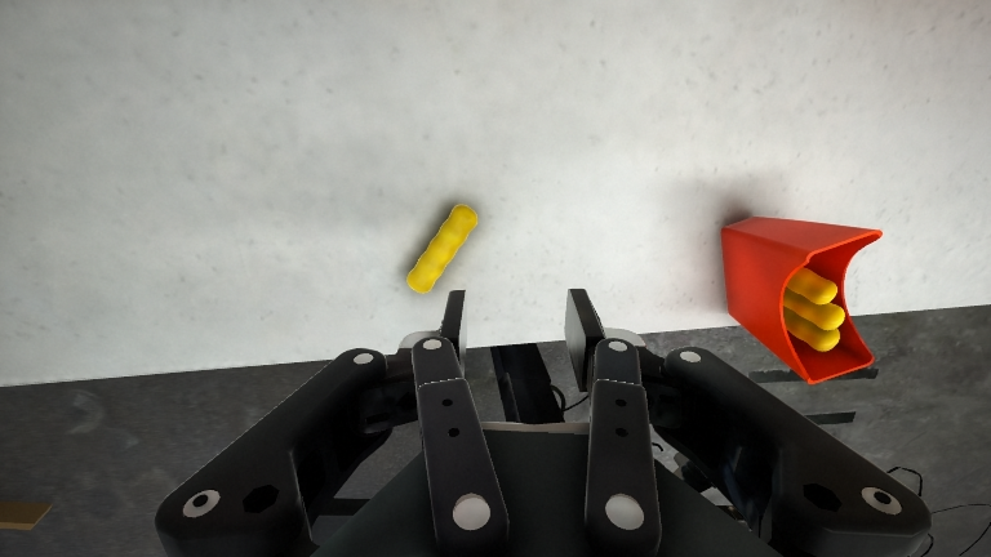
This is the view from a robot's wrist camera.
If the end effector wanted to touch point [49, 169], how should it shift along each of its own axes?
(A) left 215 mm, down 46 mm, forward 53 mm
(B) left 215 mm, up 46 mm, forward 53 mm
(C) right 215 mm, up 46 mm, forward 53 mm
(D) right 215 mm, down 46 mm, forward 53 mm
(B) left 215 mm, up 46 mm, forward 53 mm
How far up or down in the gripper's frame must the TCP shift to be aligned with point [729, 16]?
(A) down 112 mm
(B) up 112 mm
(B) up 112 mm
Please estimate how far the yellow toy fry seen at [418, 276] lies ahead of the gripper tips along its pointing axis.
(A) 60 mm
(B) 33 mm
(A) 60 mm
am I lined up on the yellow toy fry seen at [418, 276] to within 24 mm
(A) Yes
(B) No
(B) No
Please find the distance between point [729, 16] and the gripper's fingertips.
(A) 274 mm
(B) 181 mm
(B) 181 mm
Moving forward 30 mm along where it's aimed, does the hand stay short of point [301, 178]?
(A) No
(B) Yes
(B) Yes
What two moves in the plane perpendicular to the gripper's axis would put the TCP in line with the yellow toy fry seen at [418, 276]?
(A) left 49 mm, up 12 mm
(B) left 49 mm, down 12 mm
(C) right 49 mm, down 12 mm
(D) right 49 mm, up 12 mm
(B) left 49 mm, down 12 mm
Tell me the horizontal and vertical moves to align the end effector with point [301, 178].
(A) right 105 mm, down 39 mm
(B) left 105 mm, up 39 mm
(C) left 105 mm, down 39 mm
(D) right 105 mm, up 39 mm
(B) left 105 mm, up 39 mm
